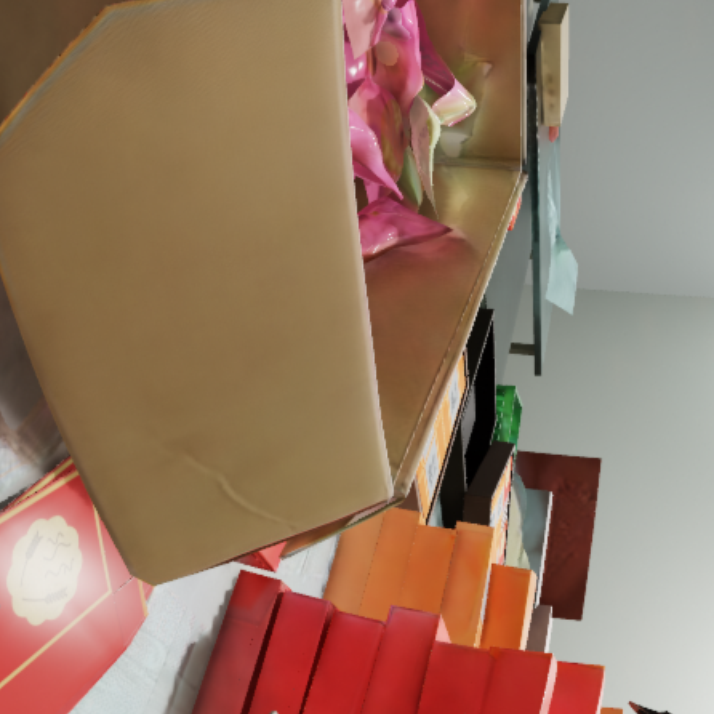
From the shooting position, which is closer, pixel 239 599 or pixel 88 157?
pixel 88 157

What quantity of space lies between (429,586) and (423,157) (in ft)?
1.65

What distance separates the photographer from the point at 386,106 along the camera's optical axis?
1.878ft

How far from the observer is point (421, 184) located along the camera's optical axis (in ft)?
2.00

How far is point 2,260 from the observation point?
0.23m

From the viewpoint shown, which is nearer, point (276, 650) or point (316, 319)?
point (316, 319)

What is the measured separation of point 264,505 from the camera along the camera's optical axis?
1.104 ft

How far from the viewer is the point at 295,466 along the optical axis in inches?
13.04

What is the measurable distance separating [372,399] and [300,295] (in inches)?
2.73

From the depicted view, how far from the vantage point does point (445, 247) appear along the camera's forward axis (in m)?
0.57

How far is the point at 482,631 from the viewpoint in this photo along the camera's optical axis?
0.84 m

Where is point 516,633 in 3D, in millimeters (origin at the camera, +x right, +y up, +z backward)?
(175, -331, -835)

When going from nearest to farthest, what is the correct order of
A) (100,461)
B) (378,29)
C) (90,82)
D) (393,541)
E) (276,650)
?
1. (90,82)
2. (100,461)
3. (378,29)
4. (276,650)
5. (393,541)

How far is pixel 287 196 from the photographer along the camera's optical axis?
258 mm

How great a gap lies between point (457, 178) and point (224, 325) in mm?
436

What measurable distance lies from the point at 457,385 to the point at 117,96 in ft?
3.50

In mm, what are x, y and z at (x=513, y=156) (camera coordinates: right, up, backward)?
(142, 183, -656)
